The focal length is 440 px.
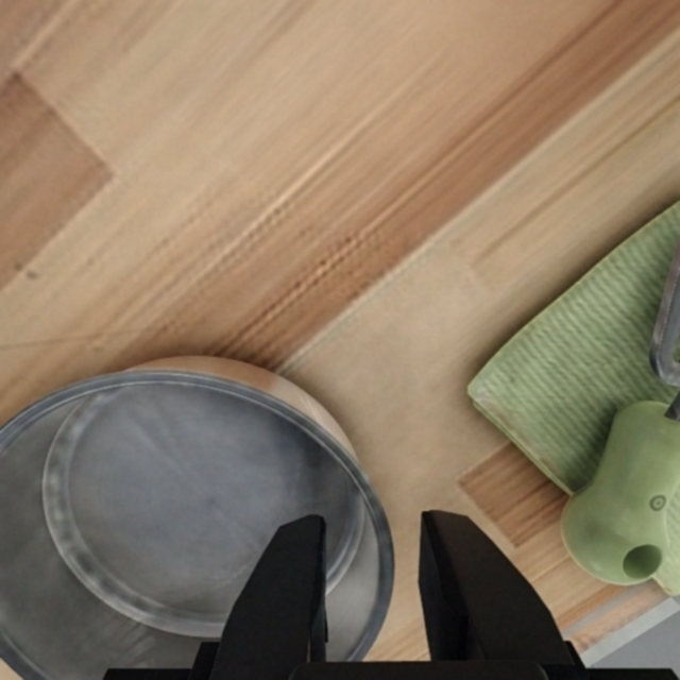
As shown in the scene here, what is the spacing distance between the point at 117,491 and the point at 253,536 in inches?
1.61

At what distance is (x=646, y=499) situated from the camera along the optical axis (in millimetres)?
104

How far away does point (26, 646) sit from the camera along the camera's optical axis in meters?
0.108

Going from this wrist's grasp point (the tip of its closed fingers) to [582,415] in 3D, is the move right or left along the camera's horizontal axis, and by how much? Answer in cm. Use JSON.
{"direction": "right", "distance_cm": 5.6}

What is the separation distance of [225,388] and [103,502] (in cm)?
7.0

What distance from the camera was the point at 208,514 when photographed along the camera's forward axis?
5.09 inches

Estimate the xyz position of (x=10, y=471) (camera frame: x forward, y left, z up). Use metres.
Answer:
(0.103, 0.077, -0.031)

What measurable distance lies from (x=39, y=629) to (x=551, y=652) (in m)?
0.121

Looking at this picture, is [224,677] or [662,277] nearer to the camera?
[224,677]

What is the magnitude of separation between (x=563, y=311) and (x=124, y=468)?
0.125 meters

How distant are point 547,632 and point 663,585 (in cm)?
9.1

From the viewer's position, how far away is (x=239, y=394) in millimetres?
89

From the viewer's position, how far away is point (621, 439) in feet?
0.353

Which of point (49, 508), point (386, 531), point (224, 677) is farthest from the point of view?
point (49, 508)

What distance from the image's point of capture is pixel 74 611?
122mm

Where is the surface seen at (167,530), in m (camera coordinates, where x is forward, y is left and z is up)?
(0.130, 0.051, -0.056)

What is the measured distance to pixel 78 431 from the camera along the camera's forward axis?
120 millimetres

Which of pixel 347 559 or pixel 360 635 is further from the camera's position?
pixel 347 559

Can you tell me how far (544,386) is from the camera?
0.115 meters

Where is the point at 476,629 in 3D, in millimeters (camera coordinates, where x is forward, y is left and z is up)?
(73, -23, -48)

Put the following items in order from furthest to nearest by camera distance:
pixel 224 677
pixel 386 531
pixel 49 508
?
1. pixel 49 508
2. pixel 386 531
3. pixel 224 677

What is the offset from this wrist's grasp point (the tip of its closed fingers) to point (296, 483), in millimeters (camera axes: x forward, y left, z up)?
(11, 21, 12)

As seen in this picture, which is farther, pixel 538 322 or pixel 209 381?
pixel 538 322

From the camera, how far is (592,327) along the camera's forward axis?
0.365 ft

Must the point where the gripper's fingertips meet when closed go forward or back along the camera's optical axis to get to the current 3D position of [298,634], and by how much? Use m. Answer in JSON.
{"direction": "back", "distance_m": 0.041}

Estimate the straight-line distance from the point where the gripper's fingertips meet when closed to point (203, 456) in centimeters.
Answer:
5.2
